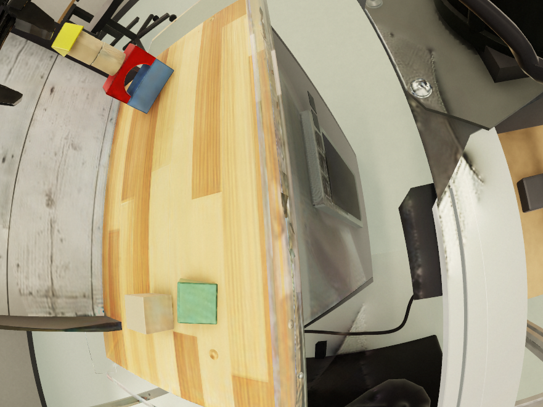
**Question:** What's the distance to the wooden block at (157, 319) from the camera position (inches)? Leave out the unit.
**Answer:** 6.8

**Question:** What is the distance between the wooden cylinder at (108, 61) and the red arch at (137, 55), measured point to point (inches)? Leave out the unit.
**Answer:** 1.2

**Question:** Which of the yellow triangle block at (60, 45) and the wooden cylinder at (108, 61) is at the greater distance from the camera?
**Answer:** wooden cylinder

